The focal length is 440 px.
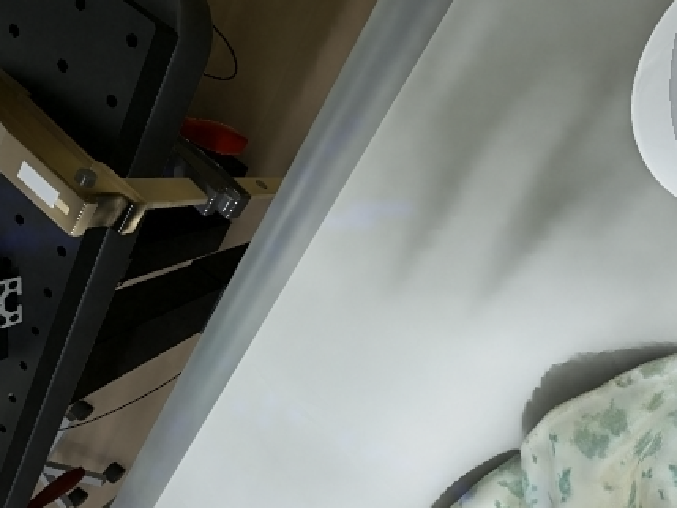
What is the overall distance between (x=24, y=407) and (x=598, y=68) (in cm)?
37.9

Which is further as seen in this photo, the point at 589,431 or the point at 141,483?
the point at 141,483

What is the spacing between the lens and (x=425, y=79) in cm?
19.9

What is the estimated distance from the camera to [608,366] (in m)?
0.192

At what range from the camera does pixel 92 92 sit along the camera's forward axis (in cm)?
23.2

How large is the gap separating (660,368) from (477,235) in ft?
0.330

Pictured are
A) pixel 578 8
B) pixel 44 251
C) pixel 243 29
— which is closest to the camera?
pixel 578 8

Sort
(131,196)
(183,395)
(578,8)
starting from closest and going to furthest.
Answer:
(578,8), (131,196), (183,395)

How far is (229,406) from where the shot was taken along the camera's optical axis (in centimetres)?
28.2

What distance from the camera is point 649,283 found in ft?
0.587

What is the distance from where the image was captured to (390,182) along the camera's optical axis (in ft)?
0.702

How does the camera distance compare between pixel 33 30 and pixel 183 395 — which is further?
pixel 183 395

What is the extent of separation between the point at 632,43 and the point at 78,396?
0.522m

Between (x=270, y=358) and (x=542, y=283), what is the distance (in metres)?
0.159

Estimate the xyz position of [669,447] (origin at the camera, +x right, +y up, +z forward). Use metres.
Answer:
(0.156, -0.091, 0.181)

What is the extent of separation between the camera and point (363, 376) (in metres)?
0.242

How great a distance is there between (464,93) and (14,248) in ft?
0.851

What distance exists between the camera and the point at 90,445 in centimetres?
149.3

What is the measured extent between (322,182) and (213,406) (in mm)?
163

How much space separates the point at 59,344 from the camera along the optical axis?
0.295 m

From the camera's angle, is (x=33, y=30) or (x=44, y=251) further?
(x=44, y=251)

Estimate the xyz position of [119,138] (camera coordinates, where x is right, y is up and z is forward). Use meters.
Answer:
(-0.104, 0.055, 0.234)

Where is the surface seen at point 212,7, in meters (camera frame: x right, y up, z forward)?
(-0.257, 0.519, 1.013)
